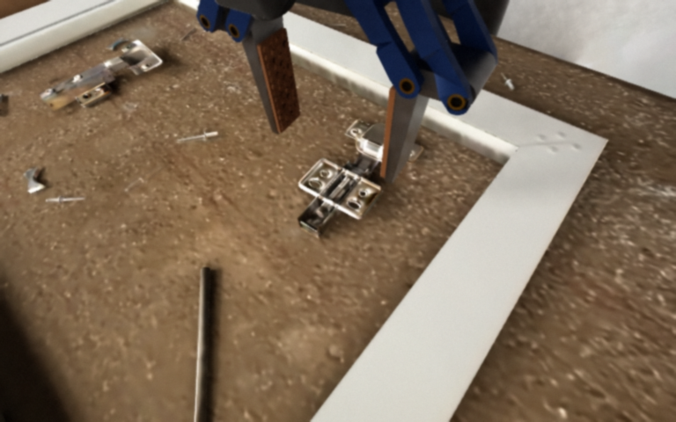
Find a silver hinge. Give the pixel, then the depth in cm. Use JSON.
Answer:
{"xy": [329, 203], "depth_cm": 21.7}

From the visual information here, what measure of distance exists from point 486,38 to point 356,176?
0.416 ft

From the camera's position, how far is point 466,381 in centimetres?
14.5

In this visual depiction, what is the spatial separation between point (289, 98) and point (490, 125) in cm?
15.3

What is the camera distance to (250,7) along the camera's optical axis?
88mm

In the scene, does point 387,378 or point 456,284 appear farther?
point 456,284

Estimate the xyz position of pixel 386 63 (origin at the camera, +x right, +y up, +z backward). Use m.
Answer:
(0.017, 0.052, -0.112)

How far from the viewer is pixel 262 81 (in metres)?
0.164

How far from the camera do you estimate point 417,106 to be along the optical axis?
130 mm

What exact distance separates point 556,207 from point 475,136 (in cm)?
7.8

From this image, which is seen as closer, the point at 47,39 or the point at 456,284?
the point at 456,284

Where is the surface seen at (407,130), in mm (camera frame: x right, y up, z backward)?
(29, 34, -136)

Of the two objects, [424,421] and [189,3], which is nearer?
[424,421]

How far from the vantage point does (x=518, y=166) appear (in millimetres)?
215

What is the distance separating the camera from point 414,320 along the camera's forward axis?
0.161 meters

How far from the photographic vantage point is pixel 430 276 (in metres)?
0.174

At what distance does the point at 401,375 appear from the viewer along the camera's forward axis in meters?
0.148

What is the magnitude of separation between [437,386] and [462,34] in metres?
0.148
